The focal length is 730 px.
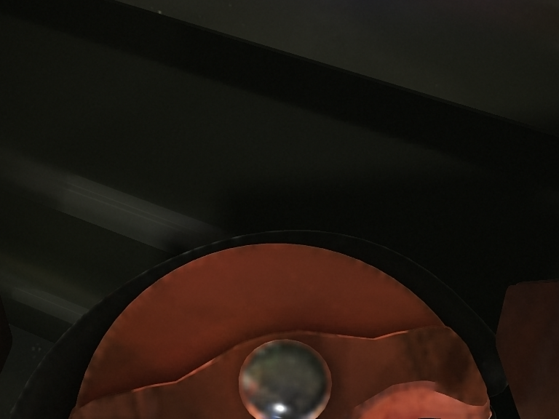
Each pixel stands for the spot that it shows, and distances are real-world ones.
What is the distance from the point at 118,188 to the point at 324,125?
0.105 m

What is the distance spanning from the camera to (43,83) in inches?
10.97

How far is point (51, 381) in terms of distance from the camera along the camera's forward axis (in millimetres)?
117

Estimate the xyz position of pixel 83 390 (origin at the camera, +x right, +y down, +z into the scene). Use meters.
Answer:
(-0.029, 0.027, 0.107)

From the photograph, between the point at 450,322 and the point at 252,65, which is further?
the point at 252,65

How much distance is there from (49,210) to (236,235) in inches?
3.39

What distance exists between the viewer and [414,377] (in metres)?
0.100

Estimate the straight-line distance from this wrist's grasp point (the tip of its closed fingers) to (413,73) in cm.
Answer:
7.8

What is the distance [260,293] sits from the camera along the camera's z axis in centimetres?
11.8

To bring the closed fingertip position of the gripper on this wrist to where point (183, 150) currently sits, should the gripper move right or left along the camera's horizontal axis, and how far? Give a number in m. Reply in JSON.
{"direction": "left", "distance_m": 0.032}

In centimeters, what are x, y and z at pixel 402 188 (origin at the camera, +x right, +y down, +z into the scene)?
(4.1, -0.7, 24.1)

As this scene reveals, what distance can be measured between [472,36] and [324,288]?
0.221 feet

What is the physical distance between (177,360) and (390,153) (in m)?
0.138

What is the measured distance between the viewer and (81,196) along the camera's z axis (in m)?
0.305

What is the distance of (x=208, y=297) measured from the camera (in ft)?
0.385

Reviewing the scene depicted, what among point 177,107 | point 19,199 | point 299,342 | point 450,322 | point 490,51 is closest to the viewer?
point 299,342

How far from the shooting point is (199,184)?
0.285 m

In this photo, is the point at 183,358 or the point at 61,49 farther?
the point at 61,49

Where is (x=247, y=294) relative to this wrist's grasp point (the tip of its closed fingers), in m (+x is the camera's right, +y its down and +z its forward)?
(-0.001, -0.001, 0.010)

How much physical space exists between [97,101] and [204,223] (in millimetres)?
63

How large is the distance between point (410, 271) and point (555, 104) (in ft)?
0.171

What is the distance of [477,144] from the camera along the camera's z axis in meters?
0.216

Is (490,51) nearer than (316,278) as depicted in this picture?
No

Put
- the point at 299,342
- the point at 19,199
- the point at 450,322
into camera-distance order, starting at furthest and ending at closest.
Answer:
the point at 19,199 → the point at 450,322 → the point at 299,342

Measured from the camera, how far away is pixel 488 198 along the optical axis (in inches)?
9.02

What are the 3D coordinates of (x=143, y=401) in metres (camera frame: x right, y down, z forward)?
(-0.018, 0.026, 0.097)
